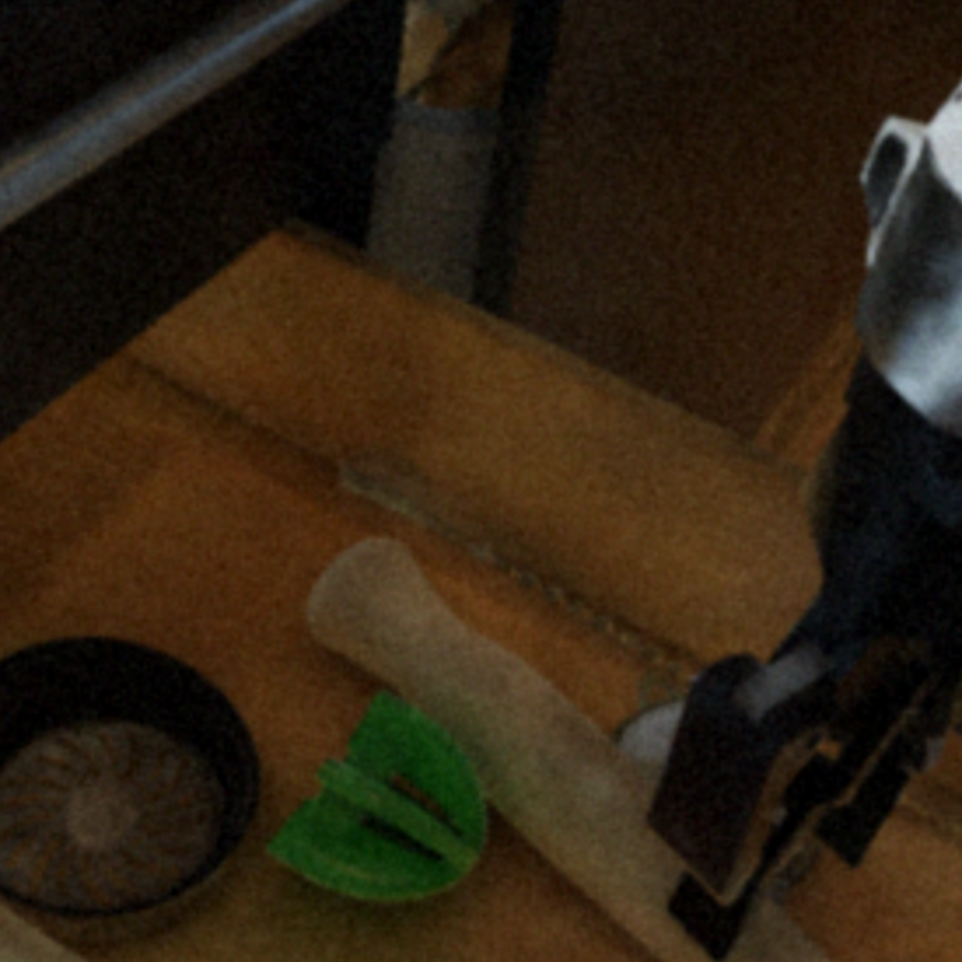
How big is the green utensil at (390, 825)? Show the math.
Physical span ≈ 5.1 cm
Edge pixels: (346, 892), (451, 735)
Apparent span = √((451 − 346)² + (892 − 735)²) = 189 px
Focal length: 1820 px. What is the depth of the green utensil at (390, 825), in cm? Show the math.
Distance = focal length × physical span ÷ apparent span = 1820 × 5.1 ÷ 189 = 49.1 cm
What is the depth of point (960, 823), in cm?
59.9
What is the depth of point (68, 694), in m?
0.56
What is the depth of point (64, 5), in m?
0.43
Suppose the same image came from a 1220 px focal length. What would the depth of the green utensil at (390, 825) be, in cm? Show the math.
Distance = focal length × physical span ÷ apparent span = 1220 × 5.1 ÷ 189 = 32.9 cm
